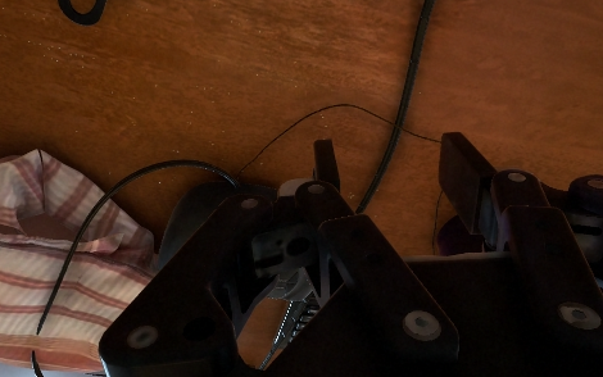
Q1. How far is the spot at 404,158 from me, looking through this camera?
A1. The spot at 404,158 sits about 13.0 in away.

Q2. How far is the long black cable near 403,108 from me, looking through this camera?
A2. The long black cable near 403,108 sits about 11.6 in away.

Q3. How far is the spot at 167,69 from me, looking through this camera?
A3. The spot at 167,69 sits about 10.9 in away.

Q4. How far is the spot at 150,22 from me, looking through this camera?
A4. The spot at 150,22 sits about 10.1 in away.

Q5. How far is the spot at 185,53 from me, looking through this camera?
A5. The spot at 185,53 sits about 10.6 in away.

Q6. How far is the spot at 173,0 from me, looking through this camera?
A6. The spot at 173,0 sits about 9.7 in away.

